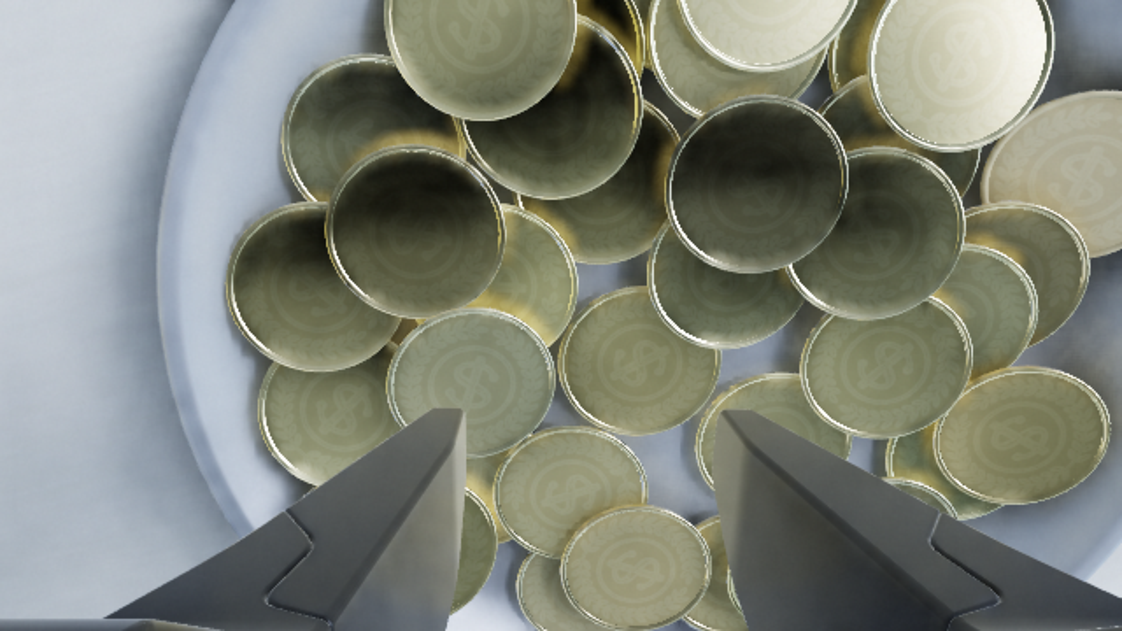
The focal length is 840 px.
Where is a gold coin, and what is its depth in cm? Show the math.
Pixel: (482, 381)
Edges: (400, 345), (546, 413)
Apparent size = sqrt((546 - 400)^2 + (413 - 345)^2) = 161 px
Actual size ≈ 3.3 cm
Distance from the camera = focal length * actual size / apparent size = 840 * 3.3 / 161 = 17.2 cm
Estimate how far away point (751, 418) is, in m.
0.102
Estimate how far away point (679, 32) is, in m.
0.148
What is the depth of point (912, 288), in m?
0.162
